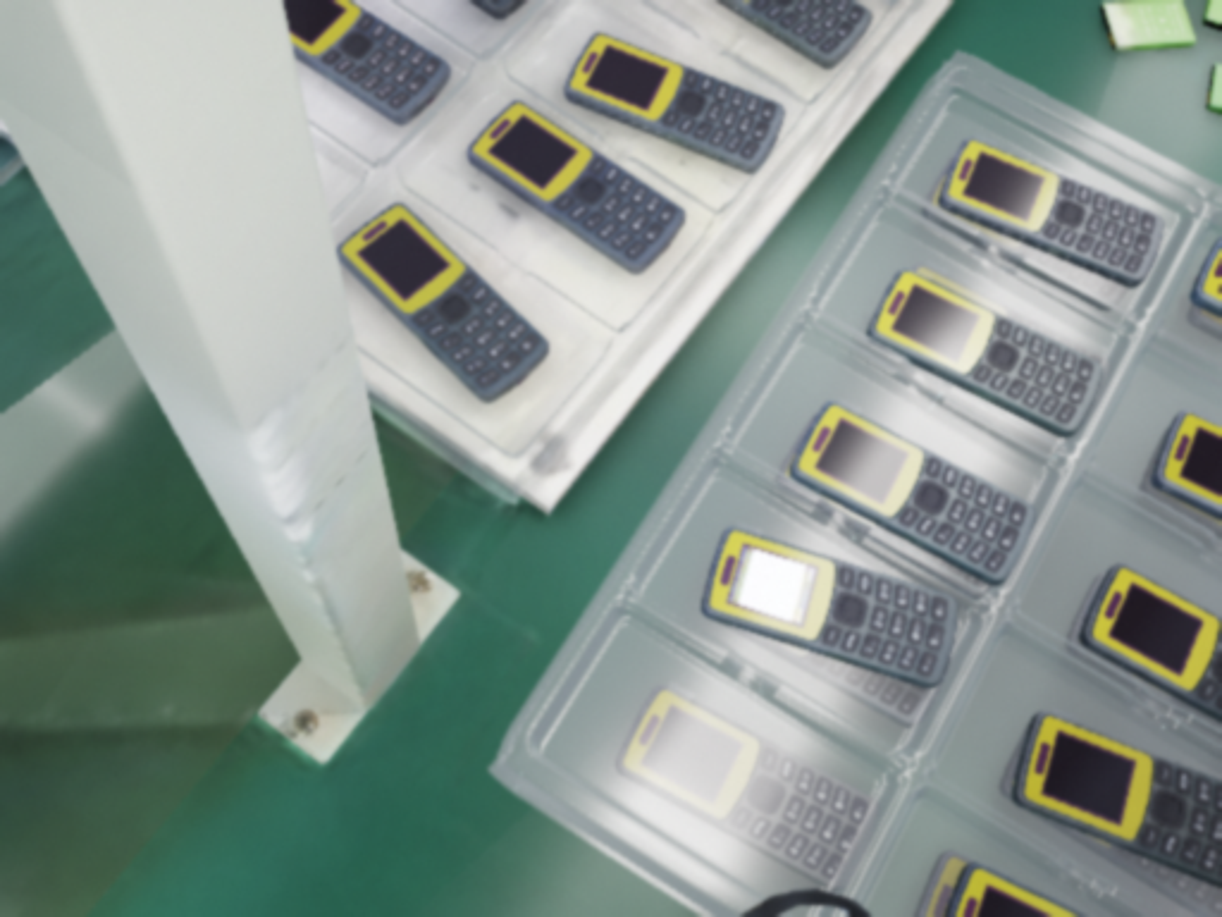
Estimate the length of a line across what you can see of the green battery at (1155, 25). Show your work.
Actual span ≈ 5.5 cm
Opposite edges: (1105, 25), (1190, 25)
Span in pixels = 1190 - 1105 = 85 px
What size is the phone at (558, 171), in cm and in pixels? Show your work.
Actual span ≈ 12.3 cm
Opposite edges: (488, 124), (668, 246)
Span in pixels = sqrt((668 - 488)^2 + (246 - 124)^2) = 217 px
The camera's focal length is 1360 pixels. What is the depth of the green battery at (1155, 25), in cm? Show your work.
Distance = focal length * actual span / span in pixels = 1360 * 5.5 / 85 = 88.0 cm
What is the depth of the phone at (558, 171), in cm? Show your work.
Distance = focal length * actual span / span in pixels = 1360 * 12.3 / 217 = 77.1 cm
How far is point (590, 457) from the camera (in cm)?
70.4
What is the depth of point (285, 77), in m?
0.259
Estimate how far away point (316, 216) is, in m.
0.304
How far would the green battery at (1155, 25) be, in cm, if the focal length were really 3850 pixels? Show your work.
Distance = focal length * actual span / span in pixels = 3850 * 5.5 / 85 = 249.1 cm
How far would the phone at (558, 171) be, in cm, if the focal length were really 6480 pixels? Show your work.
Distance = focal length * actual span / span in pixels = 6480 * 12.3 / 217 = 367.3 cm
